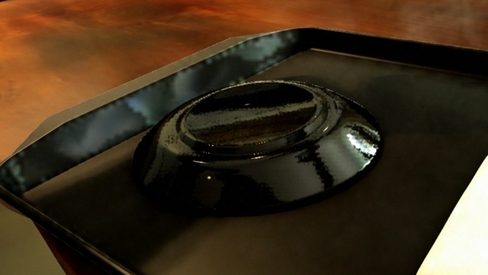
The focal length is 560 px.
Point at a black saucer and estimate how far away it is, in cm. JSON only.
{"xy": [225, 149], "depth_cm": 30.3}
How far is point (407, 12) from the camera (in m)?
0.56
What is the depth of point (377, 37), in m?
0.45
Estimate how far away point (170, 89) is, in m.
0.41
